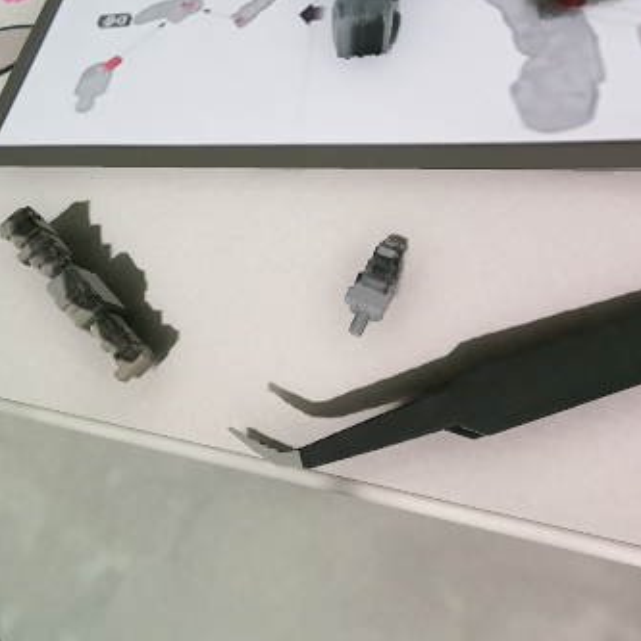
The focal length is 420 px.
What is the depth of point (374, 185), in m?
0.09
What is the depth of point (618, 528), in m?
0.06
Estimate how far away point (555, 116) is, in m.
0.08
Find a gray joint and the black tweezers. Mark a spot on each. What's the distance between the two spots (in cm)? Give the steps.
Gray joint: at (362, 301), depth ≈ 7.2 cm
Black tweezers: at (522, 376), depth ≈ 6.2 cm
Offset in the image plane ≈ 2.3 cm
Depth offset = 7.2 − 6.2 = 1.0 cm
Straight-line distance = √(offset in the image plane² + depth offset²) = √(2.3² + 1.0²) = 2.5 cm
